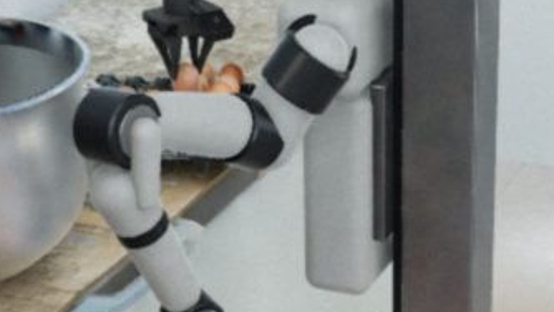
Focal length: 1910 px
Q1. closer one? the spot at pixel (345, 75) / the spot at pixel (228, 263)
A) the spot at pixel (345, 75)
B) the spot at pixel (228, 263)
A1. A

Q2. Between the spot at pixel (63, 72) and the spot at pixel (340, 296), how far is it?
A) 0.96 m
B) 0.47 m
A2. A

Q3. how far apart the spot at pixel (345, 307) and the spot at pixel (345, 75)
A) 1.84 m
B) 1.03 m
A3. B

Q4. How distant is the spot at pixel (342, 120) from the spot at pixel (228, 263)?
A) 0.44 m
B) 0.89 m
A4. A

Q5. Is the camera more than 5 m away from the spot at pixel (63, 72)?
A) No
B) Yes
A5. A

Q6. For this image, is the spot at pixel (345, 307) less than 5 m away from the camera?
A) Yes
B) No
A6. A

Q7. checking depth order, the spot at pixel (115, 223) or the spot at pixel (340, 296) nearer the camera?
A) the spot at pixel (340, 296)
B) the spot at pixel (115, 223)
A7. B

